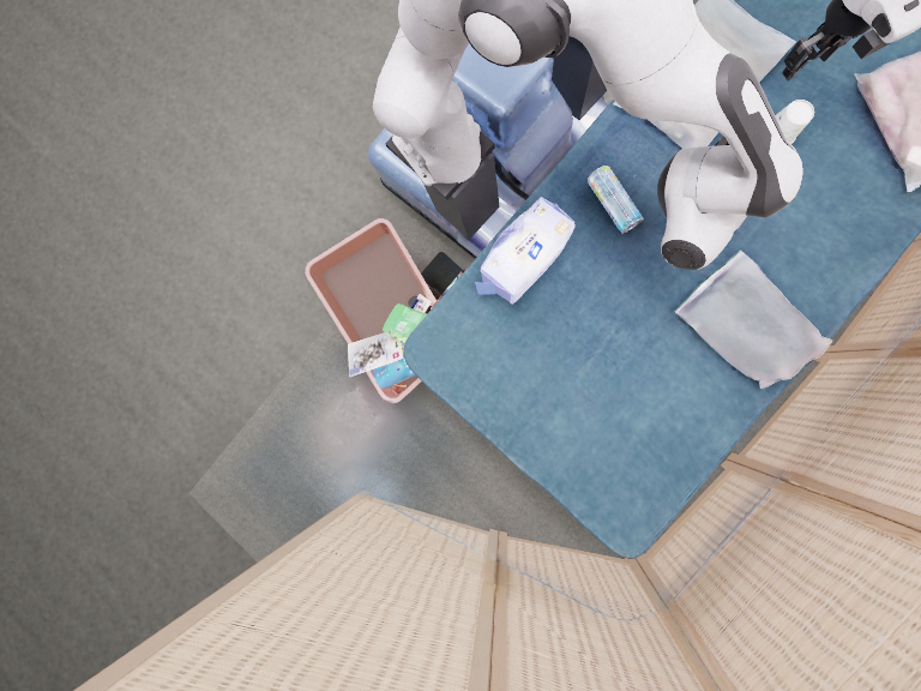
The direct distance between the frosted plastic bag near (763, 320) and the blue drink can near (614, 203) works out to 39.6 cm.
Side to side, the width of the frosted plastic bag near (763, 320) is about 17.8 cm.
